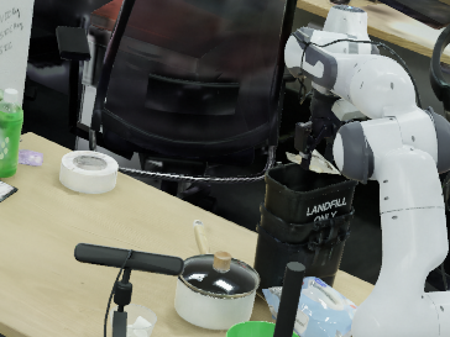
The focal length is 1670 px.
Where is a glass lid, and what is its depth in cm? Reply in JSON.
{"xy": [235, 274], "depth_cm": 342.2}
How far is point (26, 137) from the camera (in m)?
4.065
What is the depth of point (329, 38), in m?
3.239
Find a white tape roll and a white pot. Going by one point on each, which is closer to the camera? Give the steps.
White tape roll: pixel (90, 164), depth ≈ 394.1 cm
White pot: pixel (202, 307), depth ≈ 338.2 cm
Compare the depths: 338.2 < 394.1
Closer to the camera: white pot
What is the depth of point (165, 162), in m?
5.015
